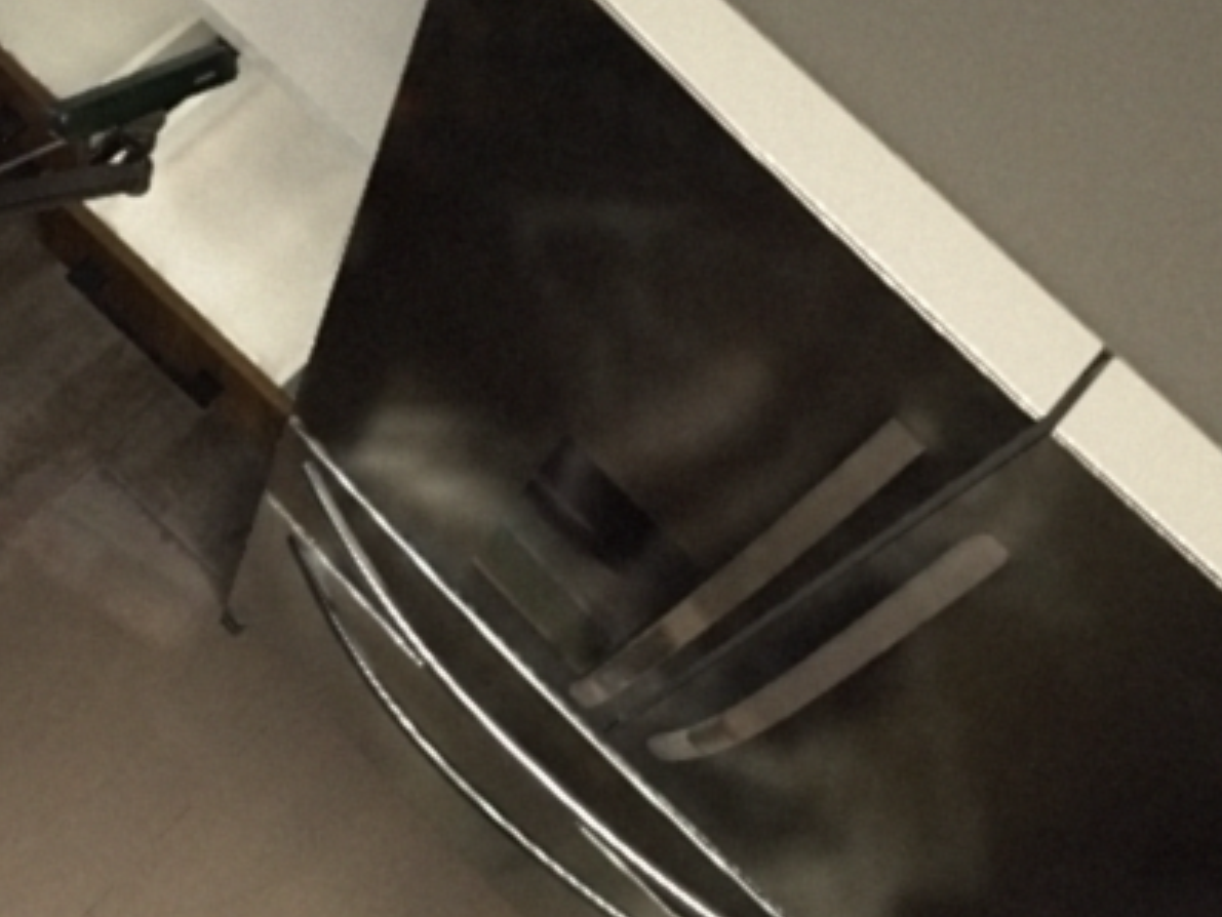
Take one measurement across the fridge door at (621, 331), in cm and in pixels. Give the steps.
Real size ≈ 44.9 cm
Endpoints: (387, 120), (860, 547)
Apparent size = √((860 - 387)² + (547 - 120)²) = 637 px
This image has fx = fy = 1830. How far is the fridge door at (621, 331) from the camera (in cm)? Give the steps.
Depth = focal length × real size / apparent size = 1830 × 44.9 / 637 = 129.0 cm
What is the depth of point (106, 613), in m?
2.655
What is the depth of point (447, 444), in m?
1.620
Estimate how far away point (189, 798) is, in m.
2.578
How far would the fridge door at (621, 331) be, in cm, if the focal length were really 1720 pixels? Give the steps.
Depth = focal length × real size / apparent size = 1720 × 44.9 / 637 = 121.2 cm
